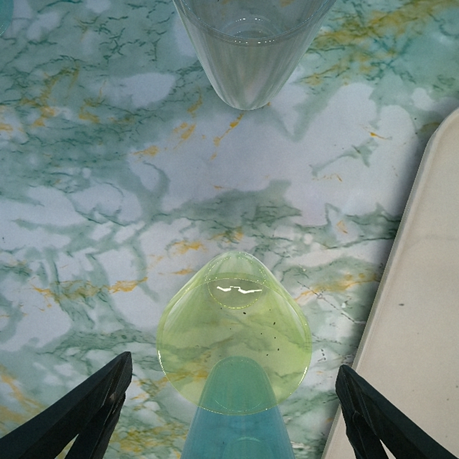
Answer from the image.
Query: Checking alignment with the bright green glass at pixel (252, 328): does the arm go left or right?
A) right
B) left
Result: A) right
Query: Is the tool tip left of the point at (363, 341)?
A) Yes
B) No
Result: A) Yes
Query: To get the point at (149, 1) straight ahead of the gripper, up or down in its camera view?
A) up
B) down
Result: A) up
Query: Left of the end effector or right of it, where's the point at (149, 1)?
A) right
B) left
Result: B) left
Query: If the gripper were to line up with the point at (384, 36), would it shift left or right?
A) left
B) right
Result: B) right
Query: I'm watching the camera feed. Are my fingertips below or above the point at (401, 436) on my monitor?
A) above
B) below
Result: A) above
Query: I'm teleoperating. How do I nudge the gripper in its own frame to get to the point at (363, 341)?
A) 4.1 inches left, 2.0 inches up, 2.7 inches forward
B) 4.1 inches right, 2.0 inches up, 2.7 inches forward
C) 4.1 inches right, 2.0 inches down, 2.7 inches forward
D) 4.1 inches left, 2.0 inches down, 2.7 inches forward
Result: C) 4.1 inches right, 2.0 inches down, 2.7 inches forward
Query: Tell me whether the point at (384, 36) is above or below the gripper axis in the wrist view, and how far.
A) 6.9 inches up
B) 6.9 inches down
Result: A) 6.9 inches up
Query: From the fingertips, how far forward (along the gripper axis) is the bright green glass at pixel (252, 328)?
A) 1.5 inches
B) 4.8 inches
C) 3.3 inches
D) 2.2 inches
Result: D) 2.2 inches
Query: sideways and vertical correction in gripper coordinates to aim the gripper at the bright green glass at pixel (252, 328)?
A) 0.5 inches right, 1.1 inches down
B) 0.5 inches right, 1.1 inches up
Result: A) 0.5 inches right, 1.1 inches down
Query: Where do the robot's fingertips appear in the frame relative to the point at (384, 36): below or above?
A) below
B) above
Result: A) below
